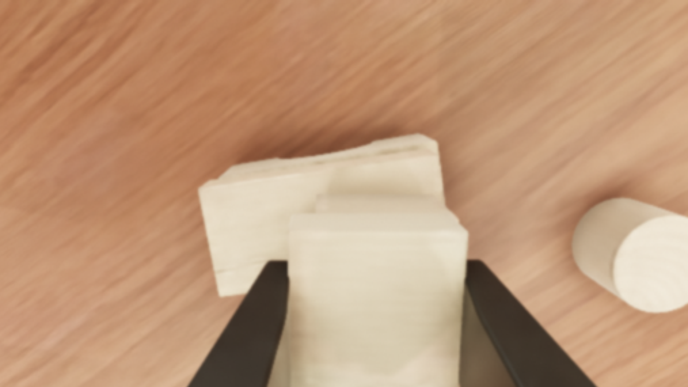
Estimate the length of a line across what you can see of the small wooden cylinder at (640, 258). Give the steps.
Real span ≈ 2.8 cm
Edge pixels: (626, 302), (658, 207)
Span in the image = √((658 - 626)² + (302 - 207)²) = 100 px
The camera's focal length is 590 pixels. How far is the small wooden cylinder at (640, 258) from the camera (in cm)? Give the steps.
Distance from the camera = focal length · real span / span in the image = 590 · 2.8 / 100 = 16.5 cm
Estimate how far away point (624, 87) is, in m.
0.183
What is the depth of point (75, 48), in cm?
18.1
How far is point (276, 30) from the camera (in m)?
0.179
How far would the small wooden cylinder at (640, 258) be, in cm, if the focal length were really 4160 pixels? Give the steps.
Distance from the camera = focal length · real span / span in the image = 4160 · 2.8 / 100 = 116.5 cm
